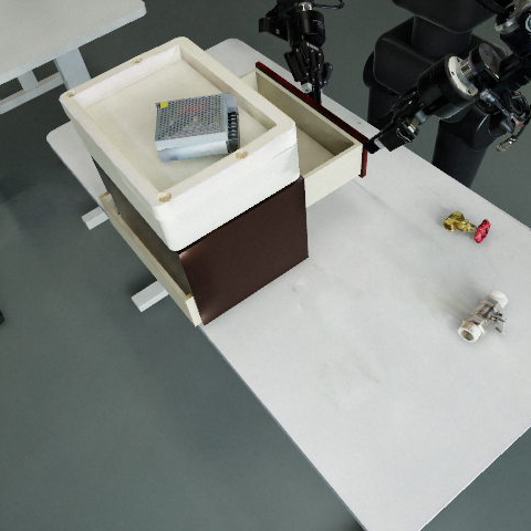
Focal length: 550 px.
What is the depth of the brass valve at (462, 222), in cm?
100.8
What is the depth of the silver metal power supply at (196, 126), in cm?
84.8
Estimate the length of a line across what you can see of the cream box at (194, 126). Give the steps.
Actual size ≈ 27.1 cm
Edge pixels: (110, 178), (255, 90)
Size in pixels = √((255 - 110)² + (178 - 90)²) = 170 px
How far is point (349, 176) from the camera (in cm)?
98.3
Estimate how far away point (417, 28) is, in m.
1.16
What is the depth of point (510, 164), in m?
2.13
